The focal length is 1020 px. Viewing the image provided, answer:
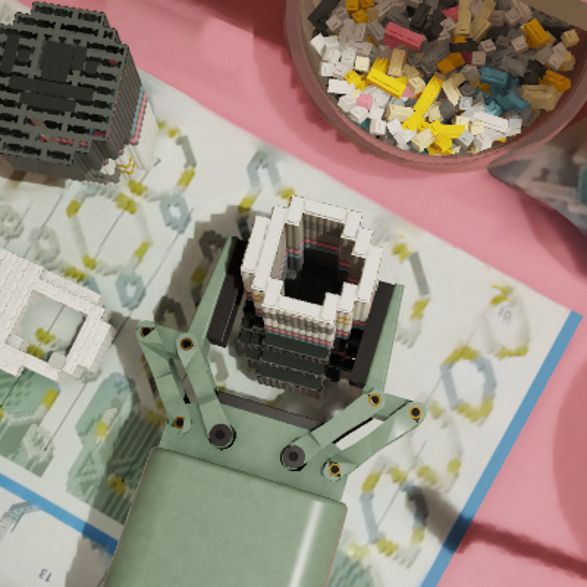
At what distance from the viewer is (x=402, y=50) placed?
1.767 feet

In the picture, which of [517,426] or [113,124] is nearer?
[113,124]

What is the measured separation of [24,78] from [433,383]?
0.26 metres

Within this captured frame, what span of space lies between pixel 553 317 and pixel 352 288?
0.17 m

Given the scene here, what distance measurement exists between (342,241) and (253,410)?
0.09 metres

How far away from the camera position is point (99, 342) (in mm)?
552

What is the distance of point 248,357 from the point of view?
524mm

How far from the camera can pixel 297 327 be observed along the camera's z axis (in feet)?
1.58

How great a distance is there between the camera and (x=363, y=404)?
46.5 cm

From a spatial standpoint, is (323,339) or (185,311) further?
(185,311)

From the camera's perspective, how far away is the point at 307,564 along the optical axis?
17.60 inches

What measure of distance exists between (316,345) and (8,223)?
0.20m

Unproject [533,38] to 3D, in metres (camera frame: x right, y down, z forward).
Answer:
(0.126, -0.133, 0.539)

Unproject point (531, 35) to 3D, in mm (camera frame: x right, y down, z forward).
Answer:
(125, -135, 539)

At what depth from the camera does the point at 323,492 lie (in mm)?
461

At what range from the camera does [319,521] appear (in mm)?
451

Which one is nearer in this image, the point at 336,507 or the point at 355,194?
the point at 336,507

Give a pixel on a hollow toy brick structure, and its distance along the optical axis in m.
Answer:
[341, 261], 0.501 m
